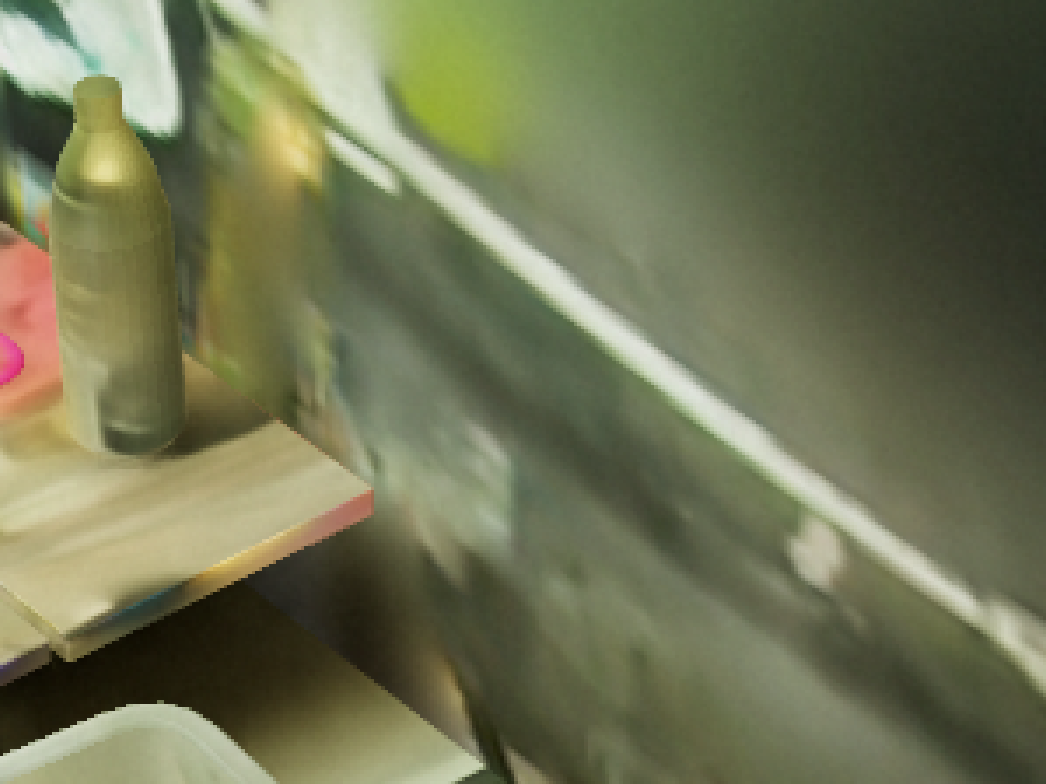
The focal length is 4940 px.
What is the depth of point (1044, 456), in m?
2.380
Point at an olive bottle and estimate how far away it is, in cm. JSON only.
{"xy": [131, 274], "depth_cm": 284.7}
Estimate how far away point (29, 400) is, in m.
2.976
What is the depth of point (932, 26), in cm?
235.4
